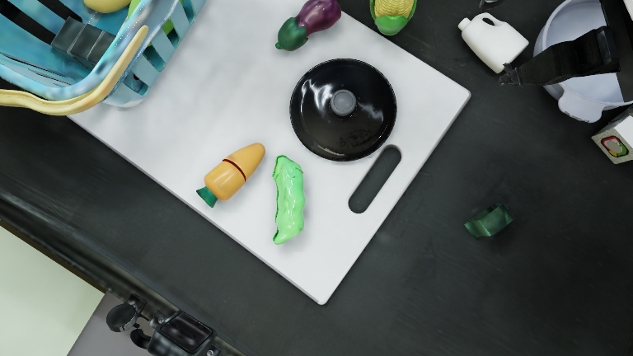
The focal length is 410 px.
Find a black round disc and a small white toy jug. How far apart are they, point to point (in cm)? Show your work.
Black round disc: pixel (359, 101), depth ≈ 44.1 cm
Small white toy jug: pixel (495, 53), depth ≈ 43.2 cm
Difference across the image ≈ 15.0 cm
Depth difference = 44.1 − 43.2 = 0.9 cm
Distance = √(difference across the image² + depth difference²) = √(15.0² + 0.9²) = 15.0 cm
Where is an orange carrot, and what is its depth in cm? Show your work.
Pixel: (218, 179)
Opposite edges: (203, 199), (237, 169)
Apparent span = √((237 − 203)² + (199 − 169)²) = 45 px
Real span ≈ 4.6 cm
Distance = focal length × real span / apparent span = 410 × 4.6 / 45 = 41.9 cm
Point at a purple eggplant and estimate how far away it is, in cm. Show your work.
Pixel: (305, 21)
Opposite edges: (277, 41), (337, 2)
Apparent span = √((337 − 277)² + (41 − 2)²) = 72 px
Real span ≈ 7.5 cm
Distance = focal length × real span / apparent span = 410 × 7.5 / 72 = 42.7 cm
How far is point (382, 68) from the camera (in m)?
0.46
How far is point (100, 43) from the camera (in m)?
0.43
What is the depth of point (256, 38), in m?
0.47
